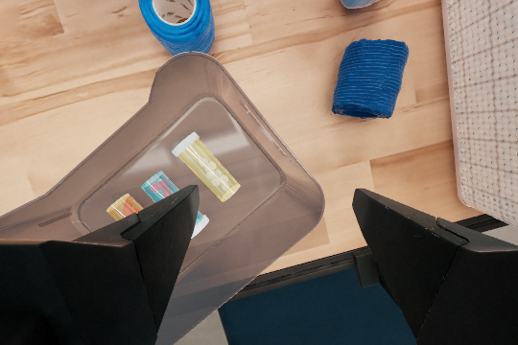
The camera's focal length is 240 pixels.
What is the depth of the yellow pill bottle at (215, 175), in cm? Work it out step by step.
True size ≈ 5.6 cm
Edges: (187, 146), (233, 194)
Apparent size = √((233 - 187)² + (194 - 146)²) = 66 px
Depth = focal length · true size / apparent size = 240 · 5.6 / 66 = 20.4 cm
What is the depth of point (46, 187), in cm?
22.0
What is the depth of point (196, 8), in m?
0.160
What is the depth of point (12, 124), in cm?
21.0
